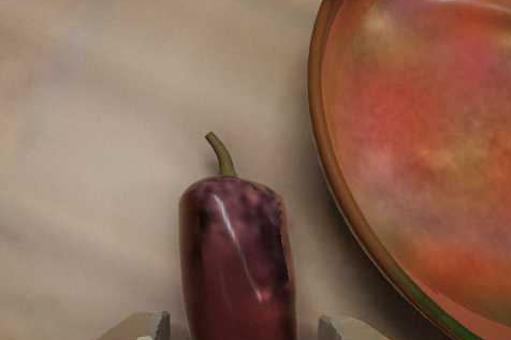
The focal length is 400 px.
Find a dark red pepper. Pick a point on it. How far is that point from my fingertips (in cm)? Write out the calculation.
Where the fingertips would meet: at (238, 339), depth: about 14.8 cm
Dark red pepper: at (249, 327), depth: about 12.8 cm
Ahead = object depth - fingertip depth = 12.8 - 14.8 = -2.0 cm
Right of the fingertips: about 0.3 cm
Down from the fingertips: about -1.2 cm
Total distance = sqrt(ahead^2 + right^2 + down^2) = sqrt((-2.0)^2 + 0.3^2 + (-1.2)^2) = 2.4 cm
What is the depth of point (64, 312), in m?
0.16
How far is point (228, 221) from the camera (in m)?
0.14
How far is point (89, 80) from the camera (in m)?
0.19
